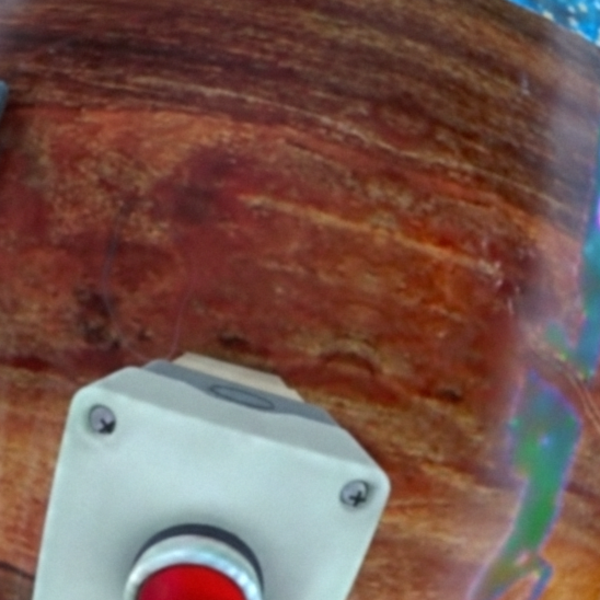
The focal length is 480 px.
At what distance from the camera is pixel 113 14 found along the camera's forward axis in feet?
0.944

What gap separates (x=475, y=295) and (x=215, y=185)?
0.188 metres

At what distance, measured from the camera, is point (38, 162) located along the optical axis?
0.913ft

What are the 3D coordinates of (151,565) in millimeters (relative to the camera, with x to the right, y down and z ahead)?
(-27, 51, 79)

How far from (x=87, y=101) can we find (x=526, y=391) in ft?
1.214

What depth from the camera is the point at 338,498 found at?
0.097 metres

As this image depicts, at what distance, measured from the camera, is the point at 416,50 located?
1.035 ft

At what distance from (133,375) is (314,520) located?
5.9 centimetres

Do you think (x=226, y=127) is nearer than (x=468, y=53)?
Yes

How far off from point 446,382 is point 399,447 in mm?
53

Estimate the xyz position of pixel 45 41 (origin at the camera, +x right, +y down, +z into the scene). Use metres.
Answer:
(-0.182, -0.195, 0.281)

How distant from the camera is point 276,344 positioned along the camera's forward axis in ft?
0.967

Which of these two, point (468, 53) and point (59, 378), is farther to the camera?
point (468, 53)

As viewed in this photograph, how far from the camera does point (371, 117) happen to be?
1.011 feet

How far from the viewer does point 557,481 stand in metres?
0.319

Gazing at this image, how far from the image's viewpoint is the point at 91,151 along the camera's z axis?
0.930ft

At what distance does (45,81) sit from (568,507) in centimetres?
51.4

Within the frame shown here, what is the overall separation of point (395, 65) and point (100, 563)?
1.116ft

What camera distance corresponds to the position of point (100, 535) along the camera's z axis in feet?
0.294

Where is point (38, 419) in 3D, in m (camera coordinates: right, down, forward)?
(-0.170, 0.079, 0.273)

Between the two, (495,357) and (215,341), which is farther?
(495,357)
